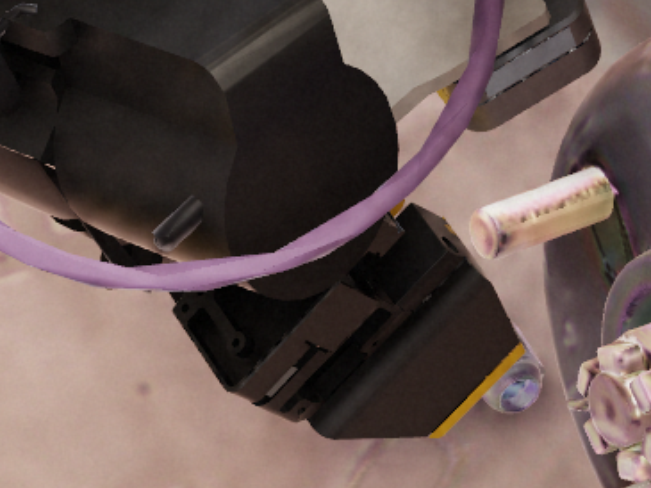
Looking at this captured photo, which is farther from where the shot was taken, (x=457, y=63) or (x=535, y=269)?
(x=535, y=269)

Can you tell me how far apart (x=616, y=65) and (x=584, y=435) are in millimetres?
89

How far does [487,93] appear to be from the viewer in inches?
45.88

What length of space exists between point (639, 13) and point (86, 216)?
14.37 inches

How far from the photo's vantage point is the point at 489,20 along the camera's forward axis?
3.507 feet

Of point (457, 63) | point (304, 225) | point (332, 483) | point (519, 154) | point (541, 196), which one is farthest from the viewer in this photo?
point (519, 154)

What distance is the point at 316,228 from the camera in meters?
1.037

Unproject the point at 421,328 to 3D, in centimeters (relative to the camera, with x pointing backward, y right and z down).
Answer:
(-118.2, 2.5, 2.2)

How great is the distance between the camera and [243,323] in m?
1.174

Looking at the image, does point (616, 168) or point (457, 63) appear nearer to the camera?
point (616, 168)

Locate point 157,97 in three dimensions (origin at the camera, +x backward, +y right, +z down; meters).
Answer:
(-1.054, -0.038, -0.034)

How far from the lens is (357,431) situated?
3.918 feet

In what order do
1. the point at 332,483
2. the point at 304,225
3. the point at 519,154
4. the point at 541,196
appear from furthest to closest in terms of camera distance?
the point at 519,154, the point at 332,483, the point at 304,225, the point at 541,196

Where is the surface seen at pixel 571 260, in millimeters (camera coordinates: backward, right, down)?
(-995, 53, 4)

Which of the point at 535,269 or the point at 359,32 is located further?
the point at 535,269

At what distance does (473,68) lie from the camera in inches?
41.78

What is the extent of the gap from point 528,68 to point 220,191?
147 millimetres

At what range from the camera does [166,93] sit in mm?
1051

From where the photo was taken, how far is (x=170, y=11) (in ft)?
3.460

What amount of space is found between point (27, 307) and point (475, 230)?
1.259 feet

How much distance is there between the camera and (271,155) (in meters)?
1.051

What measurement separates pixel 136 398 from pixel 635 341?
38.3cm

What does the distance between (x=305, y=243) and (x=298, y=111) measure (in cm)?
3.5
